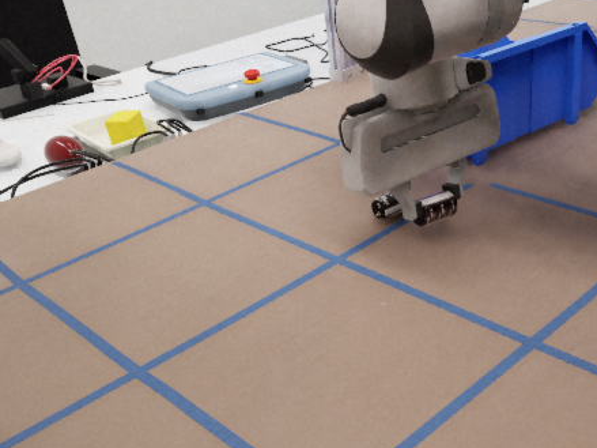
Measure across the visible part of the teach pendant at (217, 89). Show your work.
True span ~ 31.1 cm
Endpoints: (159, 105), (309, 66)
Span in the image = sqrt((309 - 159)**2 + (105 - 66)**2) = 155 px
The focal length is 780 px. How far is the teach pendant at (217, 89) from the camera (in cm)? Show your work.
Distance from the camera = focal length * true span / span in the image = 780 * 31.1 / 155 = 156.5 cm
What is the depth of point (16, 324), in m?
0.767
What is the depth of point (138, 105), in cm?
162.4
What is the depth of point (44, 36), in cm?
218.7
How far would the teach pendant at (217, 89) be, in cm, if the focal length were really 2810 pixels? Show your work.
Distance from the camera = focal length * true span / span in the image = 2810 * 31.1 / 155 = 563.8 cm
